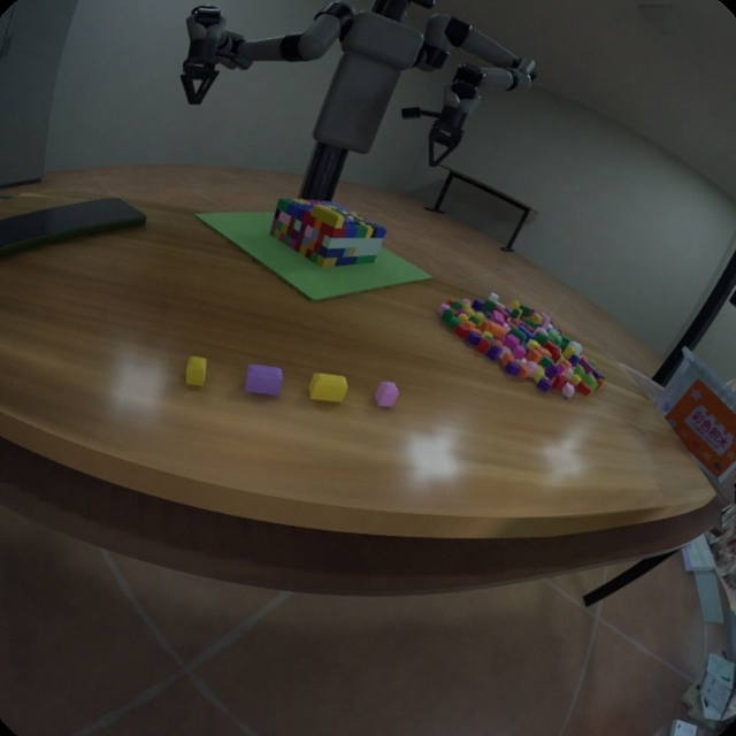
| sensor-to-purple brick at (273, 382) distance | 16cm |
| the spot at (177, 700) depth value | 27cm |
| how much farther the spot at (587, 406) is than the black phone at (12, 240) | 12cm |
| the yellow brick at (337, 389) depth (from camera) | 17cm |
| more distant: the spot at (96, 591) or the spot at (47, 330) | The spot at (96, 591) |
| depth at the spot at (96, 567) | 36cm |
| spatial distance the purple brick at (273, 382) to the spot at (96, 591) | 52cm |
